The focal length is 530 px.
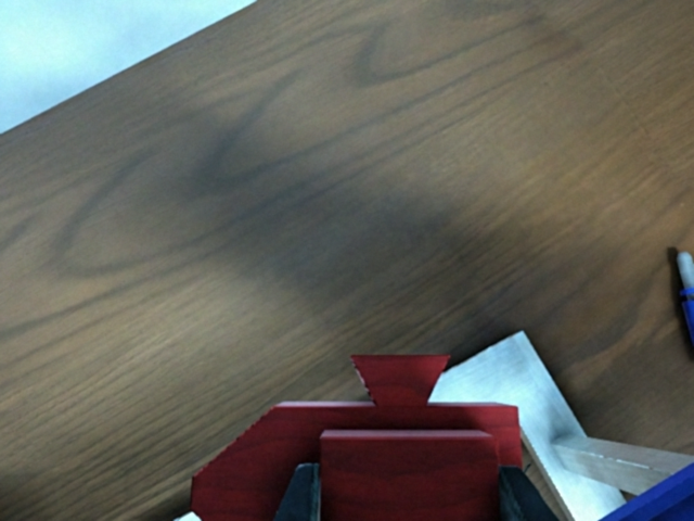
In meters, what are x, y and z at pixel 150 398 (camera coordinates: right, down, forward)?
(-0.119, 0.084, 0.322)

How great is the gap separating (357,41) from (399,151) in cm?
9.1

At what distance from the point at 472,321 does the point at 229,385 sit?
0.155 metres

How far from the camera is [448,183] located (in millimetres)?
356

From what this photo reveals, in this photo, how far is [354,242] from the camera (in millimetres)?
346

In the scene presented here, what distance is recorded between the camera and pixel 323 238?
1.138 ft

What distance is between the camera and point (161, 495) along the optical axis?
0.309 m

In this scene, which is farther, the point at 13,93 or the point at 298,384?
the point at 13,93

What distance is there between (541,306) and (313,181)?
0.168m

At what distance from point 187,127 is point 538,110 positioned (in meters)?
0.244

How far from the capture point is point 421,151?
1.187 feet

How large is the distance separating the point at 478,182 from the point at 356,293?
112 mm

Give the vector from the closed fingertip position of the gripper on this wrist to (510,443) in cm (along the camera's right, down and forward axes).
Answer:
(2.2, -0.6, 0.6)

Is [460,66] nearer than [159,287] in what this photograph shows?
No

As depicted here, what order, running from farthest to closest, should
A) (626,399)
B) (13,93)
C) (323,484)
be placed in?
(13,93)
(626,399)
(323,484)

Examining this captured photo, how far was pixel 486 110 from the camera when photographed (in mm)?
369

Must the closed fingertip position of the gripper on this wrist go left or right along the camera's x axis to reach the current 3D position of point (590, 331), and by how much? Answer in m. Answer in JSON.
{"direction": "right", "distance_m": 0.141}

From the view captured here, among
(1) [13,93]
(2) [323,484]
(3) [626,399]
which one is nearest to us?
(2) [323,484]

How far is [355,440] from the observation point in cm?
9.6

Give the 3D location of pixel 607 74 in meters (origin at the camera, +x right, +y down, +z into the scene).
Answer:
(0.184, -0.132, 0.376)

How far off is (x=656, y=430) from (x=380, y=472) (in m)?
0.292

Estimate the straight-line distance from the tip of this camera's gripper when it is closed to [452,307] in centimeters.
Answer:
24.1

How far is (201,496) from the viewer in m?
0.105

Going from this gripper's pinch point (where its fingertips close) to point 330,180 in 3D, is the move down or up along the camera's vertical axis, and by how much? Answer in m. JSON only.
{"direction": "up", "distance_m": 0.096}

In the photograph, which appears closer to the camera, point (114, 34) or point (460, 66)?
point (114, 34)

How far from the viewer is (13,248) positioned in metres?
0.346

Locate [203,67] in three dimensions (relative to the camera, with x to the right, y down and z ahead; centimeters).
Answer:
(-10.2, -13.7, 37.8)
